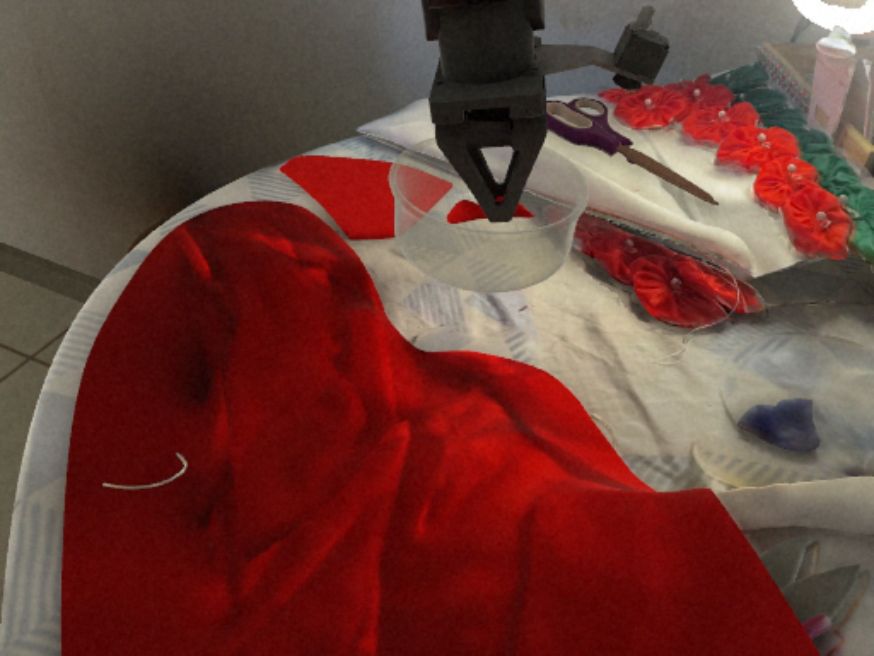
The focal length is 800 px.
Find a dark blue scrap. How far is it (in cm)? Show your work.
Location: (784, 426)
Endpoints: (737, 424), (814, 424)
Span in pixels = 814 − 737 = 77 px
Actual span ≈ 4.3 cm
Depth = focal length × actual span ÷ span in pixels = 800 × 4.3 ÷ 77 = 44.7 cm
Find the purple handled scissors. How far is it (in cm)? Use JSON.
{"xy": [605, 137], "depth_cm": 65.7}
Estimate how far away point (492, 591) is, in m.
0.318
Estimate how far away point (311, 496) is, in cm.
39.1
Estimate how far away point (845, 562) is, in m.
0.293
